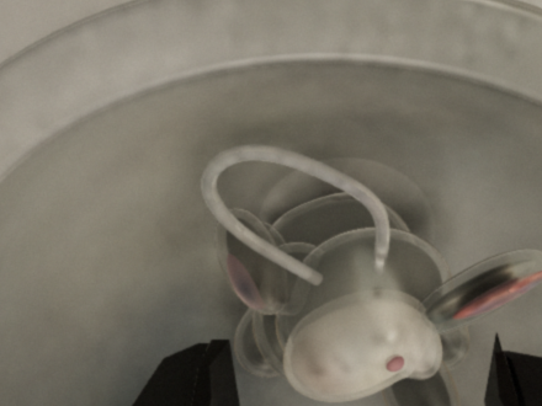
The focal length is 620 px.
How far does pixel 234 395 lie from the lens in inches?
5.10

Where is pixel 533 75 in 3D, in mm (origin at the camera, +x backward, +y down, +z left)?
(-74, -16, -33)

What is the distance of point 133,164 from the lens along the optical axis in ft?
0.44

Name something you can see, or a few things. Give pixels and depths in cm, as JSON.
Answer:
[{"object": "plush toy", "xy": [375, 297], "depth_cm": 11.5}]

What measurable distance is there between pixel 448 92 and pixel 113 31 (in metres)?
0.07

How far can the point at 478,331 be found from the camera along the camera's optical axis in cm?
16.6

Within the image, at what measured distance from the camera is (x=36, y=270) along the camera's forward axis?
13.4 cm

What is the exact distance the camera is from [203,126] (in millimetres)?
134

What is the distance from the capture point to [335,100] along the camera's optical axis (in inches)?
5.24

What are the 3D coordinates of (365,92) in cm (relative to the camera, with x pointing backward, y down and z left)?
(-12.9, -2.3, -2.0)

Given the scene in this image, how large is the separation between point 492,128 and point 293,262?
5.0cm

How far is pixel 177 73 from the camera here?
0.261ft

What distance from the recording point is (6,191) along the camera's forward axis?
103mm
